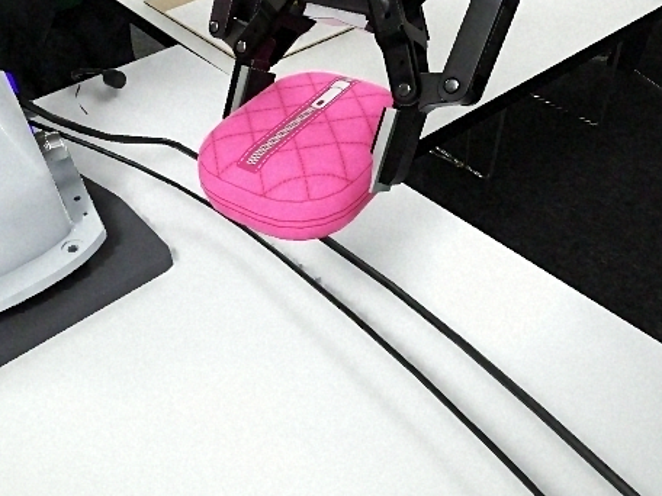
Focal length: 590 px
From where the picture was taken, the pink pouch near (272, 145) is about 9.7 inches away.
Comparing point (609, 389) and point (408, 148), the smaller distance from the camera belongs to point (408, 148).
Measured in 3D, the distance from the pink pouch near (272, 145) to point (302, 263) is 9.4 inches.
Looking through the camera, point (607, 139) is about 74.1 inches away.
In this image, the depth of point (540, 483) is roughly 14.3 inches.
